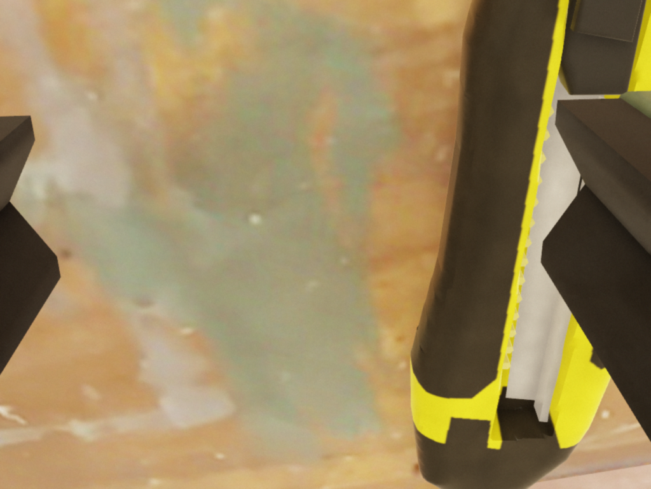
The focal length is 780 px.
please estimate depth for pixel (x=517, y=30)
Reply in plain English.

Depth: 126 mm.

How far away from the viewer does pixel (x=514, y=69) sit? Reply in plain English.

Roughly 129 mm from the viewpoint.

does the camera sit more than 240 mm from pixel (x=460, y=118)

No

